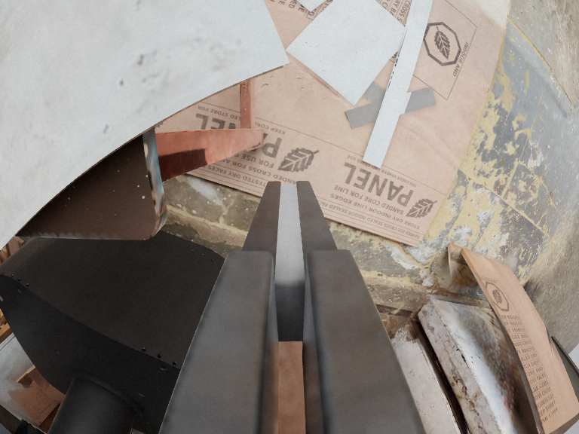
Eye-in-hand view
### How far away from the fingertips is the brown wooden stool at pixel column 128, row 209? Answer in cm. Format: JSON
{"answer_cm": 8}

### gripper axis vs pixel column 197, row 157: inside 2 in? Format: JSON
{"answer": false}

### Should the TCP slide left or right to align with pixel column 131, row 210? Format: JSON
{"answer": "left"}

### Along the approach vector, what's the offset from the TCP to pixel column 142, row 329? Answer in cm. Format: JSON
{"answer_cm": 11}

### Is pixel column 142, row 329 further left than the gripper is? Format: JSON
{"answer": true}

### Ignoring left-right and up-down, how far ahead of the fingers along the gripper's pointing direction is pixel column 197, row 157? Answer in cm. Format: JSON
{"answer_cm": 17}

